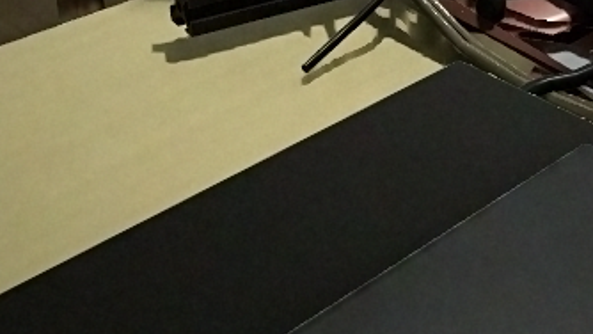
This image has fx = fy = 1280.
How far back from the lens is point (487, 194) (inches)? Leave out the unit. 17.6
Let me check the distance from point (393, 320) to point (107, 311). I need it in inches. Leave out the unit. 3.5
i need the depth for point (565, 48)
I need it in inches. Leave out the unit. 27.9
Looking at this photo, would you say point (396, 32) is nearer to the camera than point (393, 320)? No
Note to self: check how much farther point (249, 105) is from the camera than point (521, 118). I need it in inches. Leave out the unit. 7.2
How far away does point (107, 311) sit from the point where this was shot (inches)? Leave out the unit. 15.5
